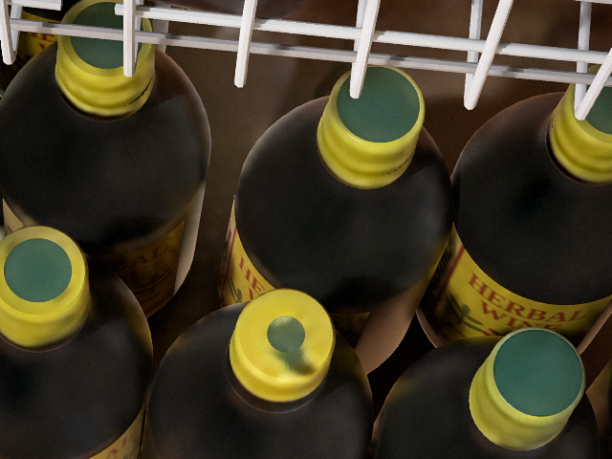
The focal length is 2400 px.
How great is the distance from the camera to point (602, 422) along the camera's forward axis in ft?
2.40

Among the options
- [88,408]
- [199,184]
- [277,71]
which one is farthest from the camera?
[277,71]

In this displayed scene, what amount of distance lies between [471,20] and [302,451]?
0.618 ft

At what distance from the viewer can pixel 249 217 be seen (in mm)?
725

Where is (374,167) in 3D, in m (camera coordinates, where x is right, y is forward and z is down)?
(0.019, 0.672, -0.017)

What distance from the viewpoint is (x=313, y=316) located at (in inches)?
25.27

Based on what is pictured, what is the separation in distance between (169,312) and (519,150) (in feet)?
0.54

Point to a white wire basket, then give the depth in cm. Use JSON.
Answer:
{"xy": [10, 41], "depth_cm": 50.5}

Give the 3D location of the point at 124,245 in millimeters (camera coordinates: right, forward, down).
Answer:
(-55, 730, 5)

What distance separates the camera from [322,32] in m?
0.49

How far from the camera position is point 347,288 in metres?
0.72

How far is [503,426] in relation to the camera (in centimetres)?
65.1

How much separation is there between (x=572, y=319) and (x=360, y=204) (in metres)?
0.10

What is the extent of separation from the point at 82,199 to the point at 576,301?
0.504 feet

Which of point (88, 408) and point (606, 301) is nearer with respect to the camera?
point (88, 408)

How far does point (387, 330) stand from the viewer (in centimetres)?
76.7

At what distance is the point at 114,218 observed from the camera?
0.71 m

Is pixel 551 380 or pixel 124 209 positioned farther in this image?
pixel 124 209
